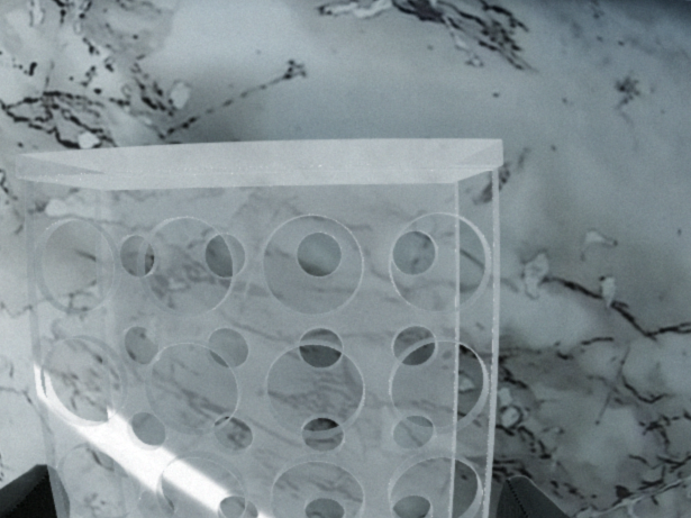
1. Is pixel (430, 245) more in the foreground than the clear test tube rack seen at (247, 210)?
Nope.
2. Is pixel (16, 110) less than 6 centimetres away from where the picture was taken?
Nope.
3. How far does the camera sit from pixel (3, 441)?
11.5 centimetres.
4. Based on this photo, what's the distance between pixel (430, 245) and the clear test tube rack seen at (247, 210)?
4.7 centimetres.
